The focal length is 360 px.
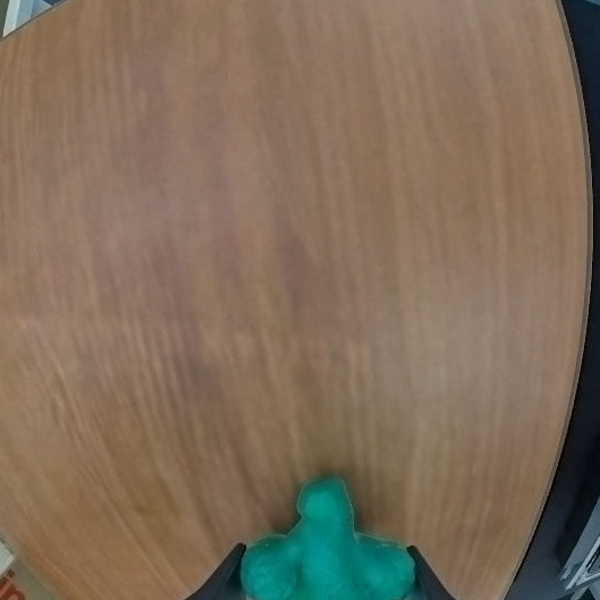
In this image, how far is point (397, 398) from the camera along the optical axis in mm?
97

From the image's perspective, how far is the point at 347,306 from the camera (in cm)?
9.1

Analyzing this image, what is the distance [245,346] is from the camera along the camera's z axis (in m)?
0.096

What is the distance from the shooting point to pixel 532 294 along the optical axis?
86 millimetres

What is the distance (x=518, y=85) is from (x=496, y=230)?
43mm

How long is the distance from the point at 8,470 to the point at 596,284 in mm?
315

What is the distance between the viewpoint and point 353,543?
3.35 inches

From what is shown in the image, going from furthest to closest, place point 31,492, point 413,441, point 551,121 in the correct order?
point 31,492 → point 413,441 → point 551,121

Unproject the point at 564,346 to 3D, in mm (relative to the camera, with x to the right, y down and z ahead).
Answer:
(83, 14, 89)

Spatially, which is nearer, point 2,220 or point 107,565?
point 2,220

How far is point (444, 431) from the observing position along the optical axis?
0.099 metres

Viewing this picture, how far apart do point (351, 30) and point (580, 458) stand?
25.7 centimetres

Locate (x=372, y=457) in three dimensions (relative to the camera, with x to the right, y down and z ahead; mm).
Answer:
(22, 50, 103)

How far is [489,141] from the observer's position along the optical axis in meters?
0.077

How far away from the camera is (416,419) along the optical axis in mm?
99

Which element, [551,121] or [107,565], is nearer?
[551,121]

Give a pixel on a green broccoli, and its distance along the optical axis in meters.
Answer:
(337, 594), 0.073 meters

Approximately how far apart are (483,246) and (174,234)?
82 millimetres
